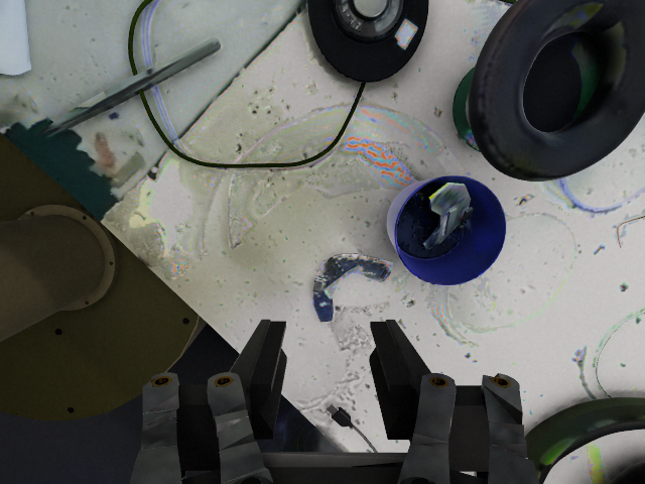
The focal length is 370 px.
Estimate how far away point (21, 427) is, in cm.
112.3
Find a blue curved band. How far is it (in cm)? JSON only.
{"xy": [340, 271], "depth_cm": 26.9}
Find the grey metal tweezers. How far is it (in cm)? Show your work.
Location: (65, 123)
Endpoints: (37, 134), (219, 43)
Size in pixels = sqrt((219 - 37)^2 + (134 - 43)^2) = 203 px
Physical size: about 13.3 cm
Depth = focal length * physical size / size in pixels = 370 * 13.3 / 203 = 24.2 cm
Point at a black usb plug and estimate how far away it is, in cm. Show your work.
Location: (338, 417)
Endpoints: (329, 405), (351, 427)
Size in pixels = sqrt((351 - 329)^2 + (427 - 405)^2) = 31 px
Physical size: about 2.5 cm
Depth = focal length * physical size / size in pixels = 370 * 2.5 / 31 = 29.8 cm
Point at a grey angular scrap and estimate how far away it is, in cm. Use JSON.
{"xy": [452, 215], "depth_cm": 23.1}
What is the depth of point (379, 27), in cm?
22.7
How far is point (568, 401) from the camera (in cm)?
29.2
